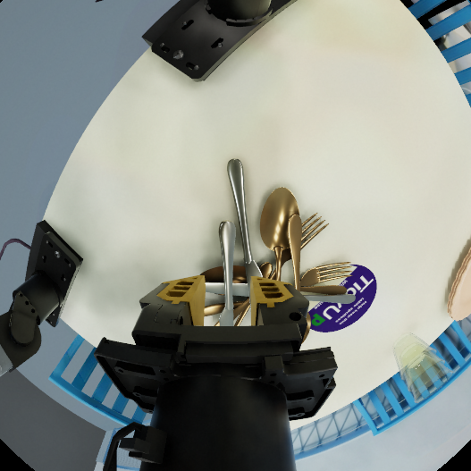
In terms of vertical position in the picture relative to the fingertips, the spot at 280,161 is further up.
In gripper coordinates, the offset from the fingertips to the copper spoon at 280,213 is 54 mm to the right, 30 mm up and 86 mm forward.
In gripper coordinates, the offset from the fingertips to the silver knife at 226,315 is 5 mm to the left, 91 mm down and 59 mm forward.
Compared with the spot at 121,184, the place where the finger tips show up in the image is lower.
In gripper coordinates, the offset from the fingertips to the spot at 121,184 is 126 mm to the left, 64 mm up and 91 mm forward.
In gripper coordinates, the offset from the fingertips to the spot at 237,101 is 8 mm to the right, 149 mm up and 94 mm forward.
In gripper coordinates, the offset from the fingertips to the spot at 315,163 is 92 mm to the right, 86 mm up and 91 mm forward.
